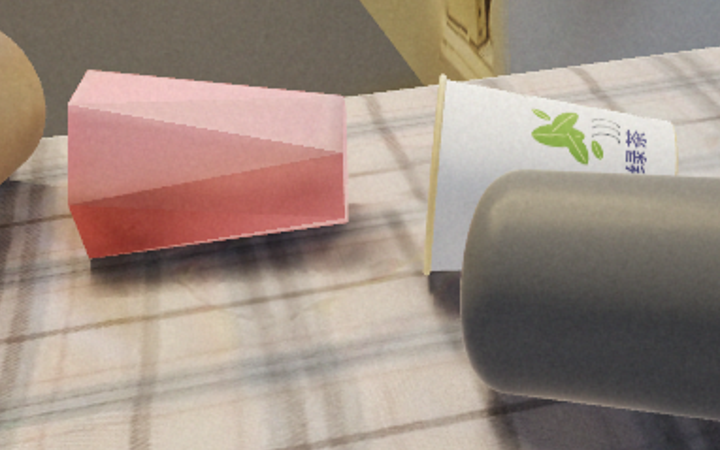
How far does the camera sit from the pink faceted cup at pixel [121, 198]? Give it in inches.
18.7 inches
From where this photo was taken, how far away is the spot at [573, 251]? Give it in inches.
14.0 inches
How distant is the spot at [541, 289] from the pink faceted cup at pixel [121, 198]? Give it in inches.
7.2 inches
Under 7.5 inches from the camera, the spot at [541, 289]?
No
Tell me the distance between the camera and the grey cup at pixel [690, 275]. Give it in inches.
13.5 inches
For the spot at [31, 70] and the spot at [592, 279], whose distance to the camera is larger?
The spot at [31, 70]
Find the distance between the spot at [155, 91] and the camera. Give it in inches.
19.3 inches
Along the optical axis, what's the offset from the spot at [526, 181] to the spot at [134, 230]? Give it in inches.
4.5 inches
